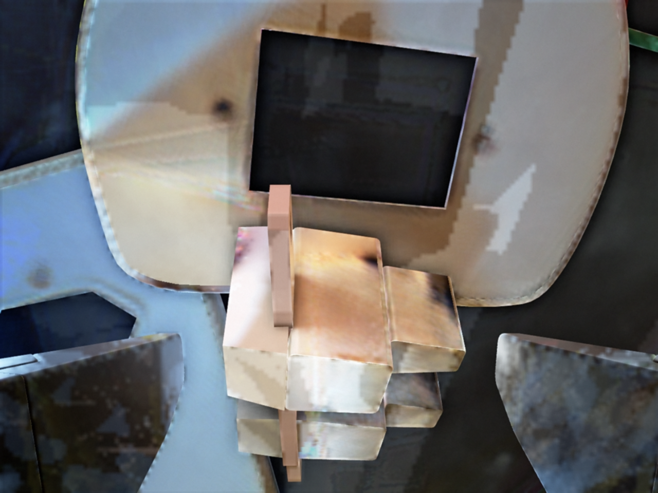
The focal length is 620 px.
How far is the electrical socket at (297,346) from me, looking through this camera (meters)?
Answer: It's about 0.113 m away.
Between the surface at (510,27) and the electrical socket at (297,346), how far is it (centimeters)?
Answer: approx 8.2 cm
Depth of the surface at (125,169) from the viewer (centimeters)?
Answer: Maybe 14.1 cm.
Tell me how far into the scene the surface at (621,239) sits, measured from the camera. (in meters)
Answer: 0.163 m.
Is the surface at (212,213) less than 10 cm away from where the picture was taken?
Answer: no
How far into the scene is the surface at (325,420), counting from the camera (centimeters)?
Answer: 13.6 cm.
